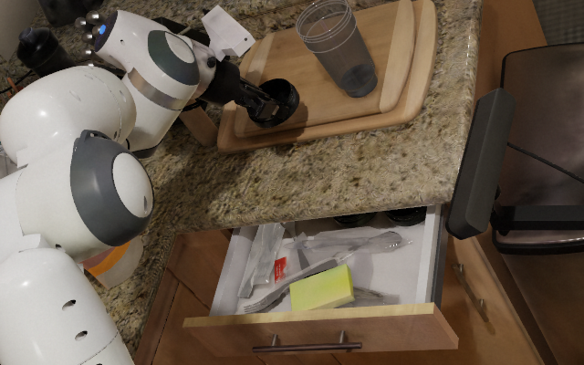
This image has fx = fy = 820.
distance camera the yellow sponge at (339, 290)
Approximately 1.40 m
distance camera the plastic fork at (265, 302)
Approximately 1.47 m
distance camera the clear plastic cup at (359, 77)
Approximately 1.44 m
